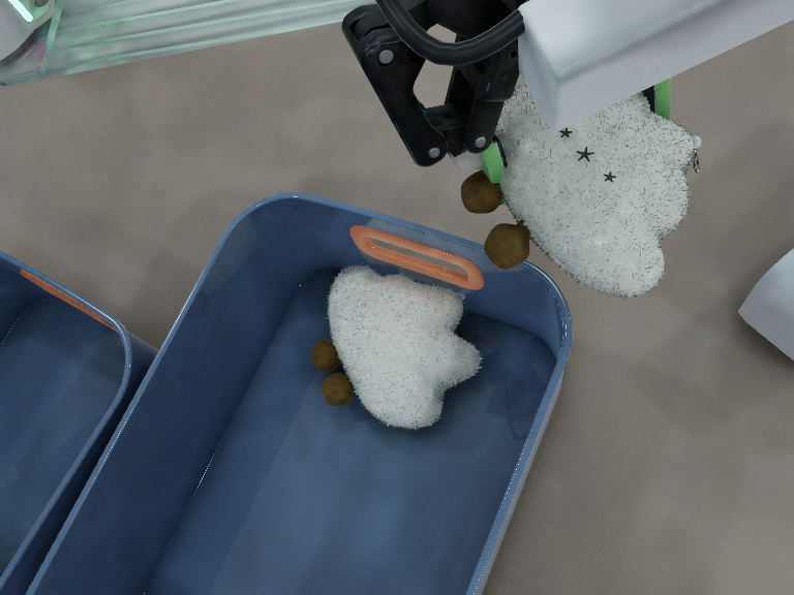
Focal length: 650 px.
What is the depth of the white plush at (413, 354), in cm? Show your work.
Actual size ≈ 9.1 cm
Edge pixels: (328, 328), (475, 374)
Size in pixels = sqrt((475 - 328)^2 + (374 - 328)^2) = 154 px
Distance = focal length * actual size / size in pixels = 650 * 9.1 / 154 = 38.4 cm
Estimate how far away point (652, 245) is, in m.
0.248
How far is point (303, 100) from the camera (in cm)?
51.2
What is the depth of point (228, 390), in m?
0.407
